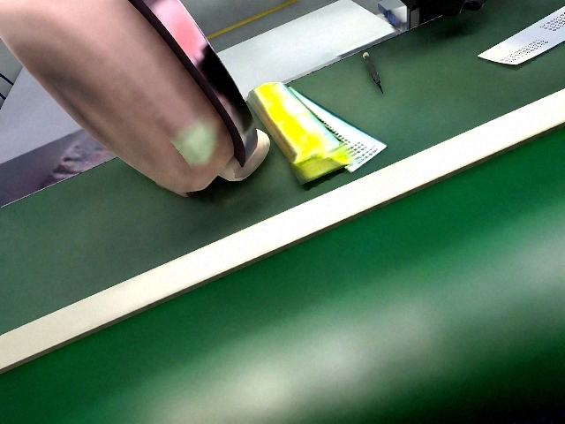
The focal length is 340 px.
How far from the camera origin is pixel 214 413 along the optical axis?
291mm

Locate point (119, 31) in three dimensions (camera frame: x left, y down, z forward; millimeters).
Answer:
(130, -144, 274)

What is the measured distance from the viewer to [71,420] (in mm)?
321

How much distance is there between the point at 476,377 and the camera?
25.7 centimetres

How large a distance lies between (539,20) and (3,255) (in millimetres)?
854

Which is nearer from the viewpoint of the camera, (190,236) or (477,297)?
(477,297)

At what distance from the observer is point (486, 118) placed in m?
0.410

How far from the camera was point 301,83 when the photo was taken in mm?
574

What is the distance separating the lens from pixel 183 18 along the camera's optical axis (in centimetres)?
28.6

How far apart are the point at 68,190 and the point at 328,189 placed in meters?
0.435

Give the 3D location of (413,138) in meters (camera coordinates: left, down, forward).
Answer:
(-0.162, -0.091, 0.423)

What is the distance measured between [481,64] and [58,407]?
0.650 m

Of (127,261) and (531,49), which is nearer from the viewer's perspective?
(127,261)

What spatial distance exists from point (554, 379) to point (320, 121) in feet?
1.238

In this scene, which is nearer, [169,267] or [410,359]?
[410,359]

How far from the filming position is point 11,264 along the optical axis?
48.1 centimetres

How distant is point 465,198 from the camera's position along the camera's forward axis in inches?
14.02

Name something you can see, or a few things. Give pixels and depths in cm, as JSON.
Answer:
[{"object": "yellow green packet", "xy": [305, 155], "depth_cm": 44.3}, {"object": "white label sheet", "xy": [372, 145], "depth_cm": 43.2}]
